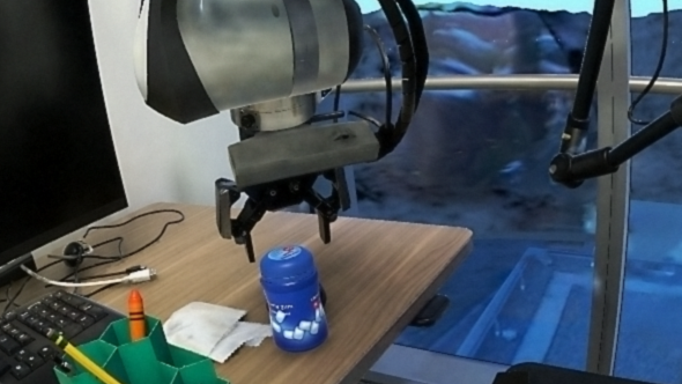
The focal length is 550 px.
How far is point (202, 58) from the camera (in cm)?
34.6
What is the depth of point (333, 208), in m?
0.622
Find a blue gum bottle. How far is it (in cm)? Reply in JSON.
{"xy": [296, 301], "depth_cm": 51.8}
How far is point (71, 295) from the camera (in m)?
0.599
